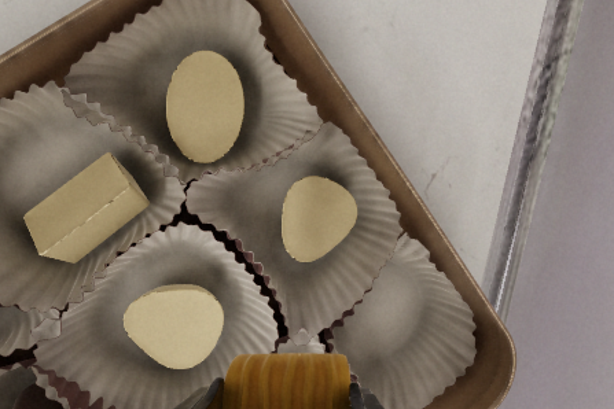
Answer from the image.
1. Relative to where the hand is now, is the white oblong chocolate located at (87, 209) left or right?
Left
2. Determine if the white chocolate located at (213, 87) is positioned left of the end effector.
Yes
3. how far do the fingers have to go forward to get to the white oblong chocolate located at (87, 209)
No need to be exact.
Approx. 6 cm
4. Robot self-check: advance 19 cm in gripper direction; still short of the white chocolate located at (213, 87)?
No
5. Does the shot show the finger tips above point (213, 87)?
No
